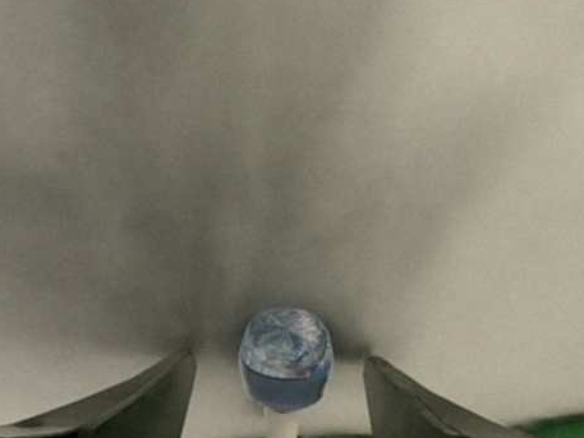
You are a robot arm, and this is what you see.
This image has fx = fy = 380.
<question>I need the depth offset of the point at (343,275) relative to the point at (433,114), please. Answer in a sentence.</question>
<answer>The offset in depth of the point at (343,275) relative to the point at (433,114) is 2.7 cm.</answer>
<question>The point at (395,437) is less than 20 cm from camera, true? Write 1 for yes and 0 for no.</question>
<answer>1</answer>
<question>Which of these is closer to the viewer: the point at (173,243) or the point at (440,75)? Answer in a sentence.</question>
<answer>In this photo, of the point at (173,243) and the point at (440,75), the one closer to the camera is the point at (440,75).</answer>
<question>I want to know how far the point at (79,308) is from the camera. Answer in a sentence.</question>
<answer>In camera coordinates, the point at (79,308) has a depth of 12.5 cm.</answer>
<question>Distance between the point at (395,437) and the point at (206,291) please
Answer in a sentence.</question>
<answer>A straight line from the point at (395,437) to the point at (206,291) would be 7.2 cm long.</answer>
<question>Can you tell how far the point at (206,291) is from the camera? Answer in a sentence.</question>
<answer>The point at (206,291) lies at roughly 12.1 cm from the camera.</answer>
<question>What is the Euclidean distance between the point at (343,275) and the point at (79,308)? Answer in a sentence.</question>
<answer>Measured point to point, the point at (343,275) and the point at (79,308) are 9.0 cm apart.</answer>
